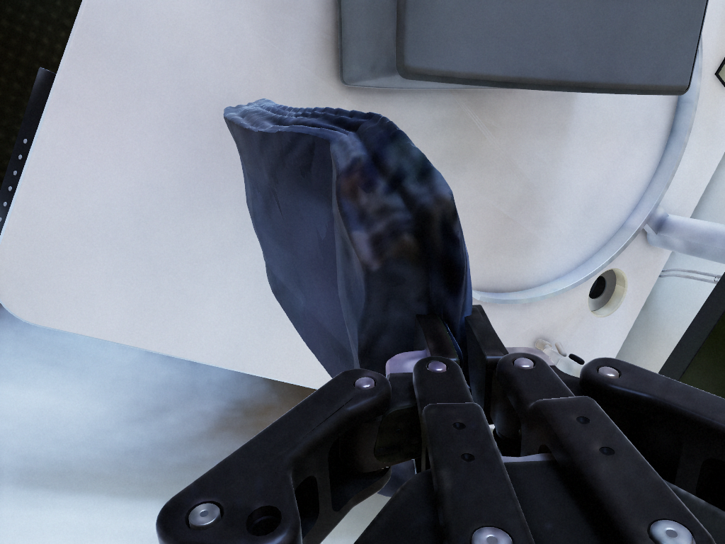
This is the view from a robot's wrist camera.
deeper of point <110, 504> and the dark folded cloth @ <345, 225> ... Point <110, 504>
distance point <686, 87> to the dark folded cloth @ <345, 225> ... 430 millimeters
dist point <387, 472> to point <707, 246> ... 630 millimeters
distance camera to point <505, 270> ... 613 millimeters
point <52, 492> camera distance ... 538 millimeters
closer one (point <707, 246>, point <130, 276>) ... Point <130, 276>
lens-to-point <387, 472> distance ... 127 millimeters
